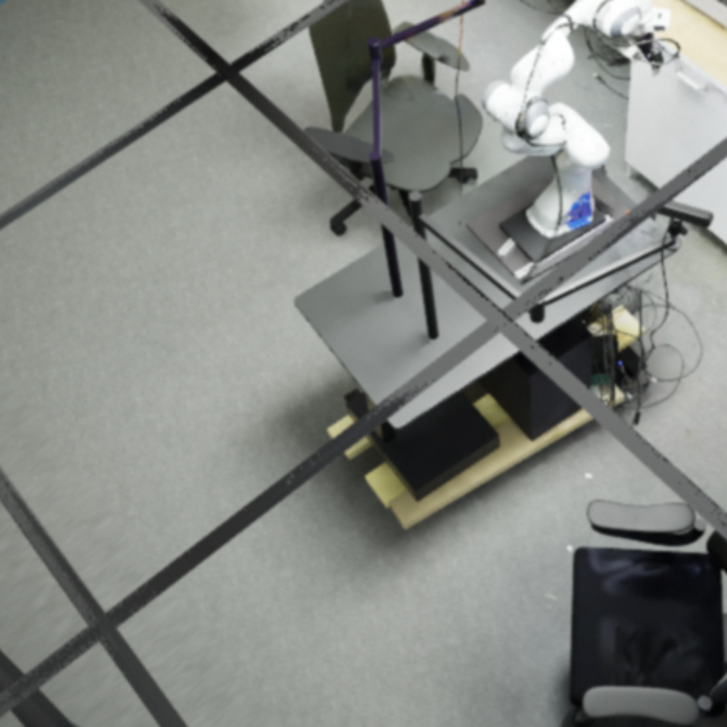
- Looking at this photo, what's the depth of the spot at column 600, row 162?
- Along the camera's viewing axis, the spot at column 600, row 162 is 3.76 m out.
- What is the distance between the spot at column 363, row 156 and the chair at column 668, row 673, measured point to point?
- Measured point to point, the spot at column 363, row 156 and the chair at column 668, row 673 are 2.09 m apart.
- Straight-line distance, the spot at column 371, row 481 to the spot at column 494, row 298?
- The direct distance between the spot at column 371, row 481 and the spot at column 494, row 298 works out to 0.87 m.
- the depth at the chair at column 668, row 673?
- The range from the camera to the chair at column 668, row 673 is 3.65 m.
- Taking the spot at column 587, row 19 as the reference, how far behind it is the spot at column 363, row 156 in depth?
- The extra depth of the spot at column 363, row 156 over the spot at column 587, row 19 is 0.98 m.
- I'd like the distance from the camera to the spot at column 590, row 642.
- The spot at column 590, row 642 sits 3.73 m from the camera.
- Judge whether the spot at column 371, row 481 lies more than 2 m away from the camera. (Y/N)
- Y
